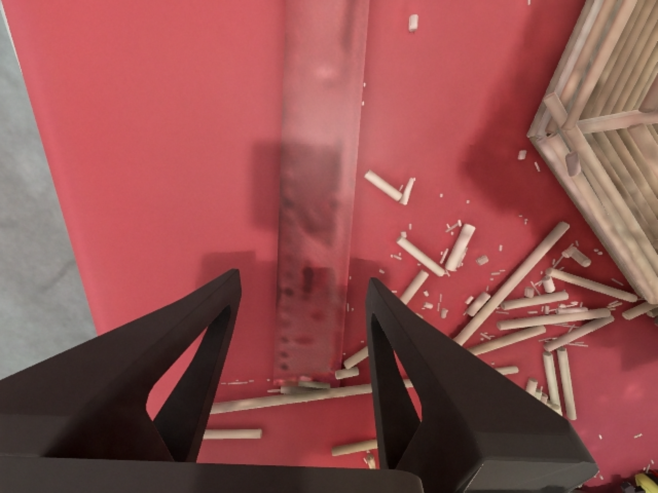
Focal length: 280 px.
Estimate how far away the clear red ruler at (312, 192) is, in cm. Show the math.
True span ≈ 3.8 cm
Opposite edges: (279, 191), (354, 194)
Apparent span = √((354 - 279)² + (194 - 191)²) = 75 px
Depth = focal length · true span / apparent span = 280 · 3.8 / 75 = 14.2 cm
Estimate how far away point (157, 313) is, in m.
0.072
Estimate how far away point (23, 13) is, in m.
0.123
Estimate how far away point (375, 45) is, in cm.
13.0
